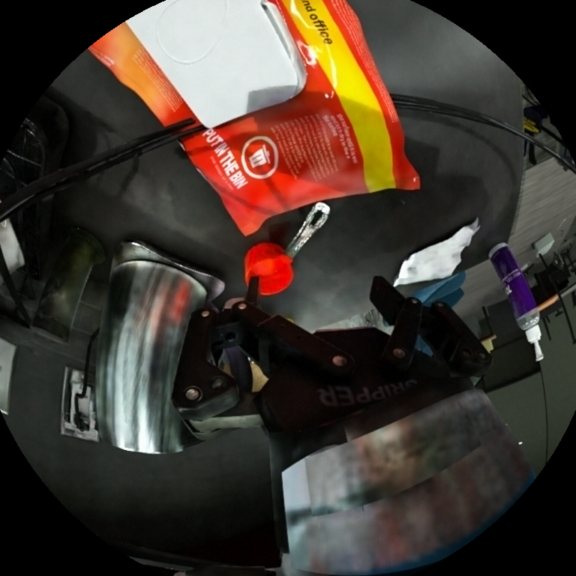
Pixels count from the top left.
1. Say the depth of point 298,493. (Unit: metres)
About 0.030 m
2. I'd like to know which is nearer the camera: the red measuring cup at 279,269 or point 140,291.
Point 140,291
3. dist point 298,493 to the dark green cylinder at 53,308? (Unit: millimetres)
About 279 mm
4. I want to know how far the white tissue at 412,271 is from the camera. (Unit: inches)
About 11.8 in
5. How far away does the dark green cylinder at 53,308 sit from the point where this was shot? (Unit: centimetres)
About 13.4 cm
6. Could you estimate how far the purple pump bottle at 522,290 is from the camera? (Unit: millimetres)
About 197 mm
